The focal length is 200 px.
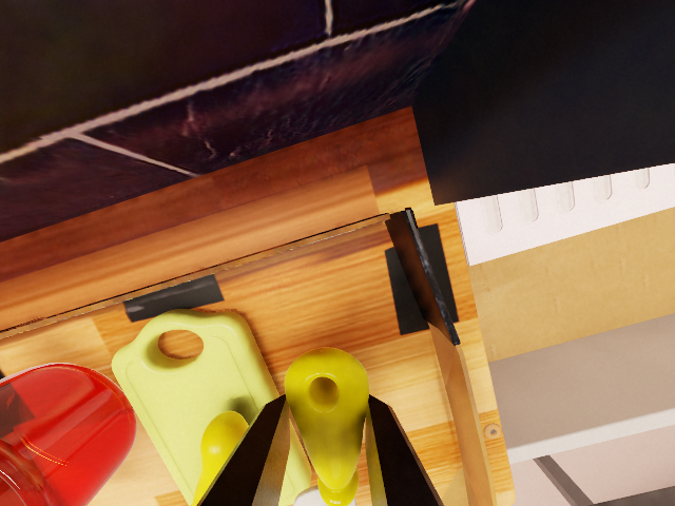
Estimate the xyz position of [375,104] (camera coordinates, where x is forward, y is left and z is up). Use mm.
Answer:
(86, -17, 64)

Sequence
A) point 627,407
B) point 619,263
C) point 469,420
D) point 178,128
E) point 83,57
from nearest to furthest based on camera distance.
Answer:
point 83,57 < point 178,128 < point 469,420 < point 627,407 < point 619,263

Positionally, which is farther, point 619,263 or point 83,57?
point 619,263

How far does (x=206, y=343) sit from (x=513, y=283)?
0.284 m

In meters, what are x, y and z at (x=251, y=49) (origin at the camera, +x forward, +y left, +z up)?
(0.046, 0.020, 0.047)

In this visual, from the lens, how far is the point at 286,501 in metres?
0.120

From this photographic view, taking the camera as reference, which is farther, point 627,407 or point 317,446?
point 627,407

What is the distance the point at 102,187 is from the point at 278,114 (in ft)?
0.270

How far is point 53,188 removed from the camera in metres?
0.074

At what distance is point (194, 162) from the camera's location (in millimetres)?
87

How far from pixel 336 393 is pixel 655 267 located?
373 mm

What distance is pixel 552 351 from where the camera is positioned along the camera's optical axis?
0.220 meters

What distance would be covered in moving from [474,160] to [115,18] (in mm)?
92

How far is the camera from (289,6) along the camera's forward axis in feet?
0.130

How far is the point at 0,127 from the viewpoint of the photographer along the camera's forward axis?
0.150 ft

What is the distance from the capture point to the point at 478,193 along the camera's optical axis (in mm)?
70

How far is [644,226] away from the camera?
20.6cm
